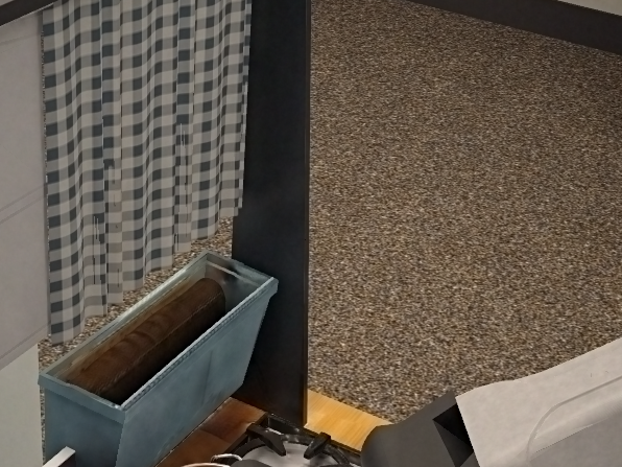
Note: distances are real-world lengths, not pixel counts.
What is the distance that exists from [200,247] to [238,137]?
56.98 inches

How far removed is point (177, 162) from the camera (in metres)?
1.078

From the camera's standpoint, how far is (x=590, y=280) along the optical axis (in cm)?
256.8

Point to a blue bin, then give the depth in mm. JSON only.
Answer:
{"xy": [102, 440], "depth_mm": 1056}

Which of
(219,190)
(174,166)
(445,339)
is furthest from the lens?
(445,339)

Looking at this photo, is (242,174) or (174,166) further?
(242,174)

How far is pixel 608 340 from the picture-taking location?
2399 millimetres

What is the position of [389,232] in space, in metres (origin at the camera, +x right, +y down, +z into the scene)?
(0.155, -0.002, 2.674)

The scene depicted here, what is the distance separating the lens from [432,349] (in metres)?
2.336

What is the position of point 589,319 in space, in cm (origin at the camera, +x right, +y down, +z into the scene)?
(50.2, 15.4, 245.3)

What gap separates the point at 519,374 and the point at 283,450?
45.41 inches

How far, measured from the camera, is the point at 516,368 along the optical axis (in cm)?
230.5

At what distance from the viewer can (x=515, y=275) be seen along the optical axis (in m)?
2.566

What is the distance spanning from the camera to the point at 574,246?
2677mm

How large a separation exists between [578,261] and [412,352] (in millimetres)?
480

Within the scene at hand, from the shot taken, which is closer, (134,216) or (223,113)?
(134,216)

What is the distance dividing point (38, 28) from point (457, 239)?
1.856m

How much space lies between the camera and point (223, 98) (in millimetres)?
1114
